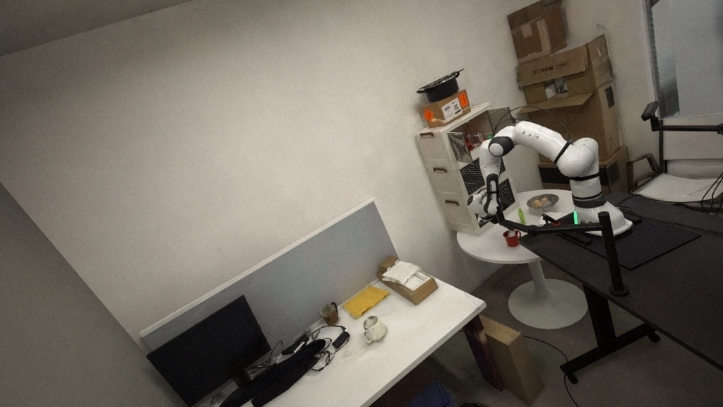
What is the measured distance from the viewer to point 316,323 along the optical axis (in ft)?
6.836

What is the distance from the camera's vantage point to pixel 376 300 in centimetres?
202.9

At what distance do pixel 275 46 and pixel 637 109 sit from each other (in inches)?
104.98

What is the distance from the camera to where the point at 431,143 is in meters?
2.171

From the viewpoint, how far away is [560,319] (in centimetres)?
223.0

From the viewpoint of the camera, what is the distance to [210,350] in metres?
1.720

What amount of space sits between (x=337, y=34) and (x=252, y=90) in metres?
0.653

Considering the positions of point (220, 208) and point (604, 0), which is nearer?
point (220, 208)

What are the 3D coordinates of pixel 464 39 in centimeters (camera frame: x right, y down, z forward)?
(78.5, -124.8, 240.1)

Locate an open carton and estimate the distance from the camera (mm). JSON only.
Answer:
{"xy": [582, 81], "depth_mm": 2281}

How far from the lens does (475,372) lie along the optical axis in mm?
2158

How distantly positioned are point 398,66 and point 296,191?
1.123 metres

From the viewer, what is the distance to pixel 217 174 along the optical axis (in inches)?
70.21

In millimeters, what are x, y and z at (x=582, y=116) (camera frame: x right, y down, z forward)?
(1700, -670, 2414)

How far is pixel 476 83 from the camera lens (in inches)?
98.33

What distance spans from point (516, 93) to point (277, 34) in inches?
79.26

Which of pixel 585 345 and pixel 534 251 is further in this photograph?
pixel 585 345

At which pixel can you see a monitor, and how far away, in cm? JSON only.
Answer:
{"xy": [201, 345], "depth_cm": 169.7}
